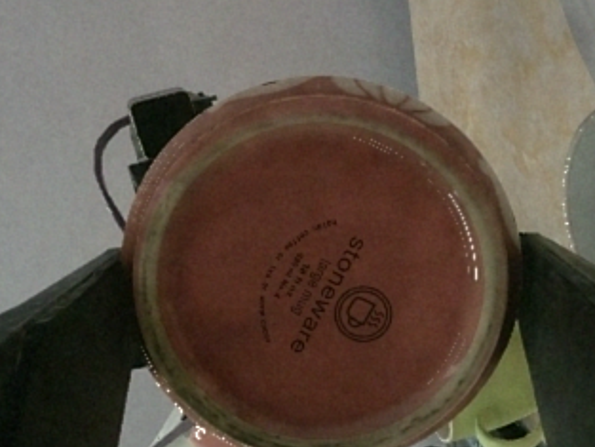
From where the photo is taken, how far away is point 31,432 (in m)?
0.099

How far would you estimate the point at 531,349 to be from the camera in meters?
0.135

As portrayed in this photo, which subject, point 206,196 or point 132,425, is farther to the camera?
point 132,425

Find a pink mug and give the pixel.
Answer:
[320, 210]

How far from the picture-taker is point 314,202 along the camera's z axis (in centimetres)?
13.5

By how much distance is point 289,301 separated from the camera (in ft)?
0.458

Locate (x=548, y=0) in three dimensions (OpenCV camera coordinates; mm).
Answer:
(157, -138, 411)

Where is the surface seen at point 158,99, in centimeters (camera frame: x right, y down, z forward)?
(-9.1, -8.0, 44.1)

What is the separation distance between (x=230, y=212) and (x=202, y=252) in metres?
0.010

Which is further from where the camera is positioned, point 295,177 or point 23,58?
point 23,58

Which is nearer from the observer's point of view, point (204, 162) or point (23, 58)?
point (204, 162)

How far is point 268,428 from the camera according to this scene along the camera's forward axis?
14.1 centimetres

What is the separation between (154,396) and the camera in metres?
0.817

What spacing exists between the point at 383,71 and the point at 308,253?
0.636 m

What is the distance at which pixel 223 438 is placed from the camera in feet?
0.477

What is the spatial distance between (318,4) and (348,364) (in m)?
0.623

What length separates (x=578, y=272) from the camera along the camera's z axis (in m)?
0.115

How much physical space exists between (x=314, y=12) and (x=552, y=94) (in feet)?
1.134
